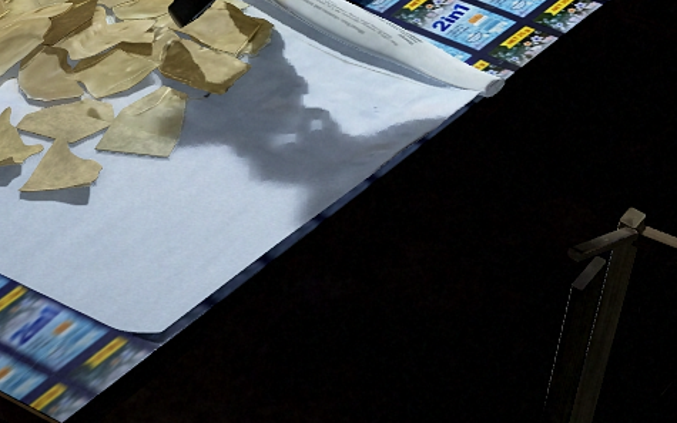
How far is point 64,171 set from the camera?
2.41 meters

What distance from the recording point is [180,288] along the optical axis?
7.394 feet

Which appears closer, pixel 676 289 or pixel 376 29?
pixel 376 29

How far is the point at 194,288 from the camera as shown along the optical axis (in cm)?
224.9

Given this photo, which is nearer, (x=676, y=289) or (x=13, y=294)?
(x=13, y=294)

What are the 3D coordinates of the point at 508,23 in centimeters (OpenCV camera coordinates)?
(17.7, -19.6, 259.1)

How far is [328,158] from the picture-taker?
2.41 metres

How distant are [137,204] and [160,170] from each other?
0.06m

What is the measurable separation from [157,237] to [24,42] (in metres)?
0.36

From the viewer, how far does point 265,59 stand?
2.56 meters

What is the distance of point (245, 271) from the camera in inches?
89.50

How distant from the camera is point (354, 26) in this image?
2.56m

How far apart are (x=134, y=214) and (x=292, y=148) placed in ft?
0.58

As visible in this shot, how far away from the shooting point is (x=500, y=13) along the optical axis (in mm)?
2608

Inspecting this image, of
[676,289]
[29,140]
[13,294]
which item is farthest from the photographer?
[676,289]

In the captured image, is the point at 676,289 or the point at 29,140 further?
the point at 676,289

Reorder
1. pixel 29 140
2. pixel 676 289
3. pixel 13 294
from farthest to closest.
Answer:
pixel 676 289 → pixel 29 140 → pixel 13 294

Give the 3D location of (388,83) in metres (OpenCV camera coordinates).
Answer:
(0.050, -0.130, 2.511)

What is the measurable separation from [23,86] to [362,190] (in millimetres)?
401

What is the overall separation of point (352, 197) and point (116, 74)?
328mm

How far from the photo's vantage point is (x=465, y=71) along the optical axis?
2497mm

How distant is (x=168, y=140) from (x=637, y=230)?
18.48 inches

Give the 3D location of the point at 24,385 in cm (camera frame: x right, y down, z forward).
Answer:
(-27.4, 15.2, 215.9)
